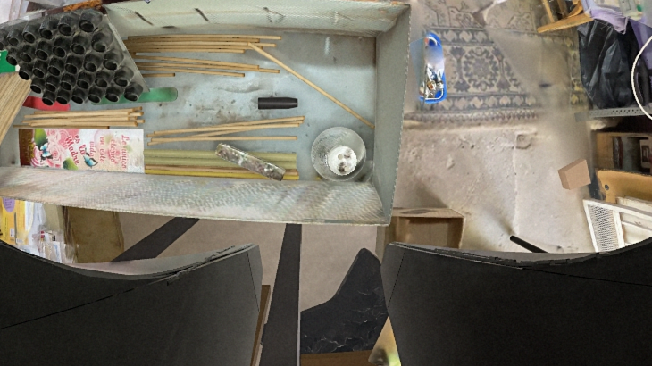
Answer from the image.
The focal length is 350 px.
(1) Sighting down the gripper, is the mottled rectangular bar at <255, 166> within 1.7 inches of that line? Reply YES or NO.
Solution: NO
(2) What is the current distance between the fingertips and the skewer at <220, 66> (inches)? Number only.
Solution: 9
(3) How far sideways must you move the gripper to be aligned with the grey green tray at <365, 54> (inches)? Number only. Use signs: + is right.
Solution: 2
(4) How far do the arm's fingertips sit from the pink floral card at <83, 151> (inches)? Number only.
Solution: 13
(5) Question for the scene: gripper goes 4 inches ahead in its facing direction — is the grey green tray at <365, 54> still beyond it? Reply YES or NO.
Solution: YES
